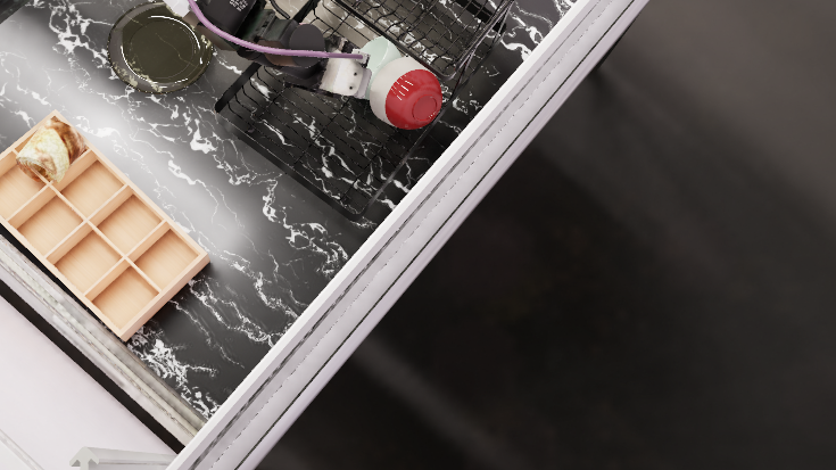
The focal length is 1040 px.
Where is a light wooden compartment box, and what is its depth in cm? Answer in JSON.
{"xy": [102, 256], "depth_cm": 150.5}
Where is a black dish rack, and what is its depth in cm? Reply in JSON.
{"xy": [474, 8], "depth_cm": 169.1}
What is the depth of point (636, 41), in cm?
266.9
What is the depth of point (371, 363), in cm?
227.5
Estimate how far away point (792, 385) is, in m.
2.462
